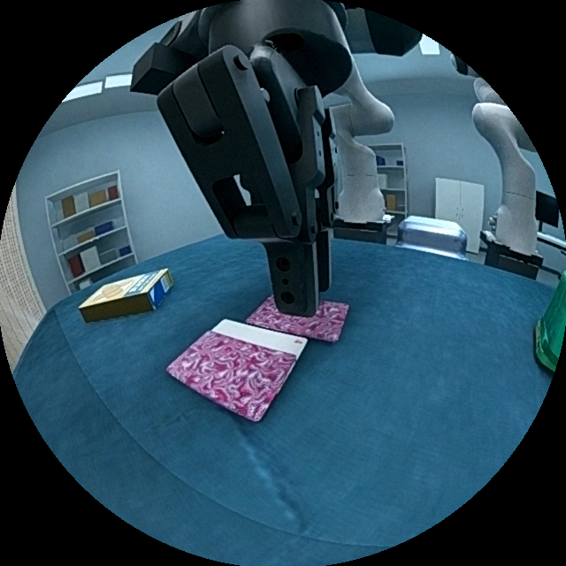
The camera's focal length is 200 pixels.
closer to camera: the surface at column 305, row 444 or the pink card located at column 201, row 368?
Answer: the surface at column 305, row 444
Find the distance between the surface at column 506, row 276 and the camera. In mm, please.
Answer: 178 mm
Judge whether the surface at column 251, row 380 lies more than 64 mm away from the camera. (Y/N)
Answer: Y
What is the depth value of the surface at column 329, row 353 (mm)?
Answer: 135 mm
depth from camera for the surface at column 303, row 217
In mm, please.
Answer: 69 mm
Estimate depth: the surface at column 369, row 287. In mm, please.
Answer: 215 mm
